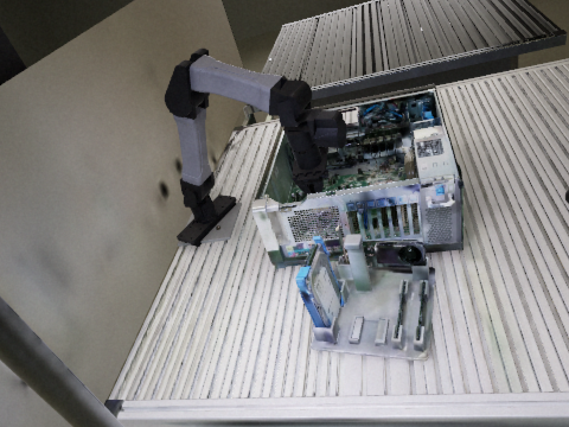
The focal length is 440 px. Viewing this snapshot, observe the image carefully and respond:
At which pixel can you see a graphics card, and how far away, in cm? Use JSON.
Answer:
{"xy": [410, 250], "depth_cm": 84.1}

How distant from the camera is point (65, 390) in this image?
252 millimetres

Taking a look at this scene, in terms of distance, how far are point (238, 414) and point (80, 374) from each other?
1120 mm

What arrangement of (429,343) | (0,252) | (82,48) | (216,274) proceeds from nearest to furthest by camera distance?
(429,343), (216,274), (0,252), (82,48)

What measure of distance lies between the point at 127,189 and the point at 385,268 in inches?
59.15

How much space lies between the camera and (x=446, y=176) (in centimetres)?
83.4

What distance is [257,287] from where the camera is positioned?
1.000 metres

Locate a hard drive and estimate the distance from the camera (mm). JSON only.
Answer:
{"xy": [328, 294], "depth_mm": 808}

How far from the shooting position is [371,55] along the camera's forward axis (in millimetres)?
1969

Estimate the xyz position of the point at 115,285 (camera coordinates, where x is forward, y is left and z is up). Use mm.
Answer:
(1865, 729, -311)

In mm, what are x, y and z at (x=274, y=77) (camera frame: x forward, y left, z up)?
(878, 20, 266)

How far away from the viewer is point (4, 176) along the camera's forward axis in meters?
1.422

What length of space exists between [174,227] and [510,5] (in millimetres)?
1920

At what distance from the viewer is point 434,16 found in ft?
7.024

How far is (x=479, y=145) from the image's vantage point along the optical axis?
3.907 feet

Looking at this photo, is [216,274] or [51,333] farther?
[51,333]

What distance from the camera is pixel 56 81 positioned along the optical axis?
67.80 inches

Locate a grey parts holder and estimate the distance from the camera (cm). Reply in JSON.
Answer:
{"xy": [381, 303], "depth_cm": 84.6}

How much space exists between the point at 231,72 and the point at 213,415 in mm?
647

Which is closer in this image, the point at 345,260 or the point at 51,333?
the point at 345,260
